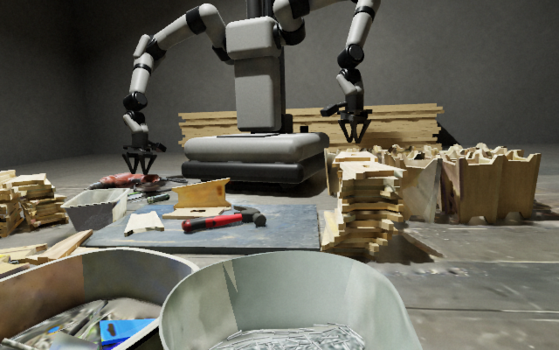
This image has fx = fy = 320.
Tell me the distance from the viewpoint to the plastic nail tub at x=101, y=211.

About 77.2 cm.

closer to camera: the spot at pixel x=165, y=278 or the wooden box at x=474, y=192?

The spot at pixel x=165, y=278 is nearer.

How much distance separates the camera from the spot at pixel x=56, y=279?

Depth: 42.4 cm.

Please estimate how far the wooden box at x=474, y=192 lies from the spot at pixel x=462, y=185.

~3.4 cm

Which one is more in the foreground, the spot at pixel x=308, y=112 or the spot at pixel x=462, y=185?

Going with the spot at pixel x=462, y=185.

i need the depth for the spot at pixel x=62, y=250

Roughly 57.8 cm.

